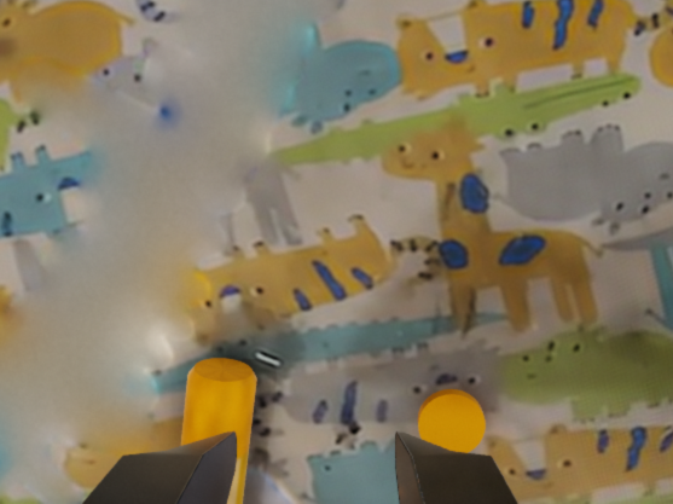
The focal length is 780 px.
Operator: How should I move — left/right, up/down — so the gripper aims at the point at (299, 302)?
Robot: Along its own axes, the gripper should go toward the point at (299, 302) by 0.6cm left and 2.2cm up.
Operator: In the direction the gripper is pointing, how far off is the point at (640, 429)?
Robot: Depth-wise, along the approach, the point at (640, 429) lies in front of the fingers by 4.5cm.
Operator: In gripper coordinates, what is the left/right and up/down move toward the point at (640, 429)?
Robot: Aligning the claw with the point at (640, 429) in the gripper's frame takes 8.0cm right and 1.0cm down.
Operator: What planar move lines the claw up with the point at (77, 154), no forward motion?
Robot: Relative to where the gripper currently aims, the point at (77, 154) lies 5.9cm left and 5.8cm up.
